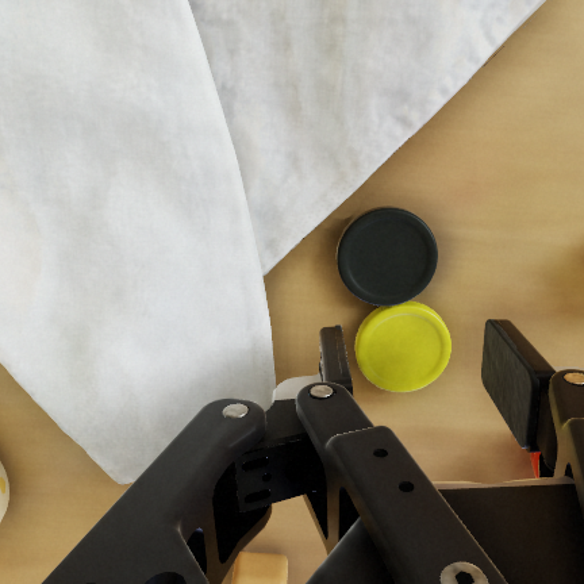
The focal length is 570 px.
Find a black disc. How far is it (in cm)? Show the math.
Pixel: (387, 239)
Opposite edges: (350, 291), (422, 220)
Span in pixels = sqrt((422 - 350)^2 + (291 - 220)^2) = 101 px
True span: about 3.1 cm
Distance = focal length * true span / span in pixels = 570 * 3.1 / 101 = 17.5 cm
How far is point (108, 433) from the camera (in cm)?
16.7
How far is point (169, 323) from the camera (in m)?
0.163
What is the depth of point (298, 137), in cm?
15.8
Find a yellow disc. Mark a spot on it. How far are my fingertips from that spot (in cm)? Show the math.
Where the fingertips would meet: pixel (411, 349), depth: about 17.1 cm
Yellow disc: pixel (402, 362), depth: about 18.9 cm
Ahead = object depth - fingertip depth = 18.9 - 17.1 = 1.8 cm
Right of the fingertips: about -0.1 cm
Down from the fingertips: about 0.6 cm
Total distance = sqrt(ahead^2 + right^2 + down^2) = sqrt(1.8^2 + (-0.1)^2 + 0.6^2) = 1.9 cm
